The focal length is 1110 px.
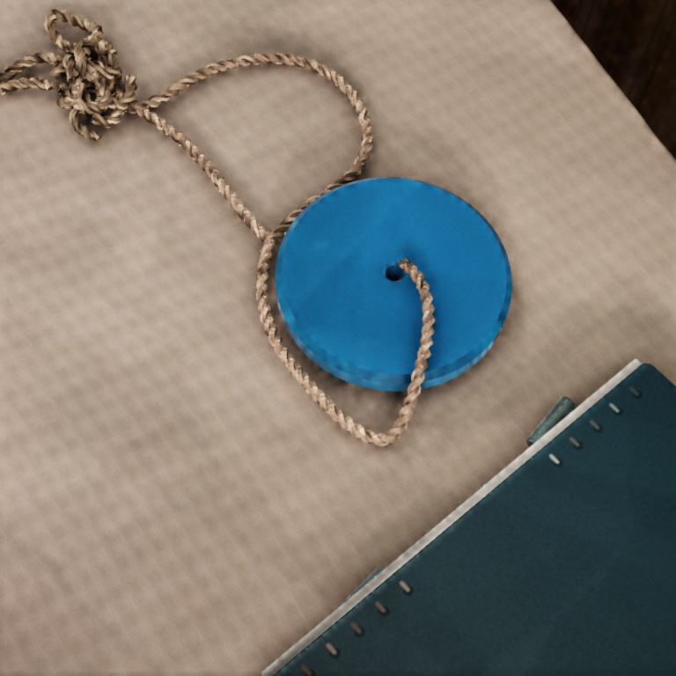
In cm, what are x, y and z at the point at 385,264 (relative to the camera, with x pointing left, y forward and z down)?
(-2.1, 49.1, -3.3)

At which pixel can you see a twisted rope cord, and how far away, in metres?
(237, 203), 0.513 metres

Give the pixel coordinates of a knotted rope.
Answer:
(97, 74)

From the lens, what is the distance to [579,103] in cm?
55.3

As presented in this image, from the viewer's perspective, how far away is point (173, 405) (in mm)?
472

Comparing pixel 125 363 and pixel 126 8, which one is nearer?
pixel 125 363

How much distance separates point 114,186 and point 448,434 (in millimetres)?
195

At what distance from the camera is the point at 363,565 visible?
0.44m

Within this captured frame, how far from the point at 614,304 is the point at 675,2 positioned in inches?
19.01

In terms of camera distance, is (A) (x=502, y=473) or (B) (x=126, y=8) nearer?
(A) (x=502, y=473)

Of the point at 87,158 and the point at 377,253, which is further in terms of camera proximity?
the point at 87,158

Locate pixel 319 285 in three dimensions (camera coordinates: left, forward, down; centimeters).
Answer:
(0.8, 48.5, -2.3)

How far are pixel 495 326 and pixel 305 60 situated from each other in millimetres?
173

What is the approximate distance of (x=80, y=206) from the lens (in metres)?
0.52

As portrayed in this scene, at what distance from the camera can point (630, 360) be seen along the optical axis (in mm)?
490

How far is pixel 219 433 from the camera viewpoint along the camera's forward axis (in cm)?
46.7

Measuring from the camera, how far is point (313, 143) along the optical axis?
0.54 metres

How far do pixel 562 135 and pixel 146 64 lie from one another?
20.9cm

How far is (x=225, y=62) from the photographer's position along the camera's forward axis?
54.9 cm
